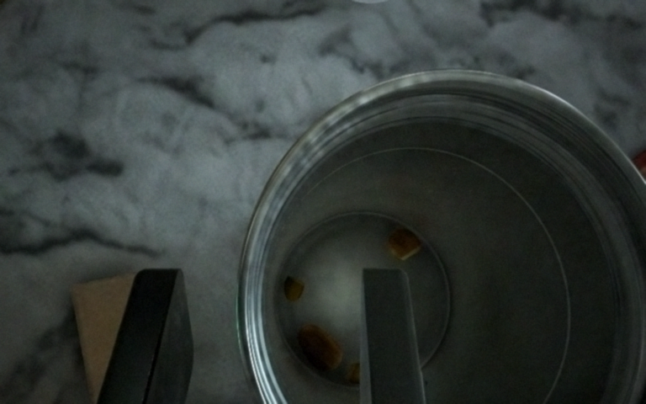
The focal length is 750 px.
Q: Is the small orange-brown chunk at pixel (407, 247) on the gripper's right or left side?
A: right
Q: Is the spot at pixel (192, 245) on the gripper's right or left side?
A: left
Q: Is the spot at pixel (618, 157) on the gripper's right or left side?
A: right
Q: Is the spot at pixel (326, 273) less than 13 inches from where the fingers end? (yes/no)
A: Yes
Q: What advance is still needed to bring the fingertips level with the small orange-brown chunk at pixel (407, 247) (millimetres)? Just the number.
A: 119
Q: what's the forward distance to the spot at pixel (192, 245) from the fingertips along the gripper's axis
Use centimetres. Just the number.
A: 11.9
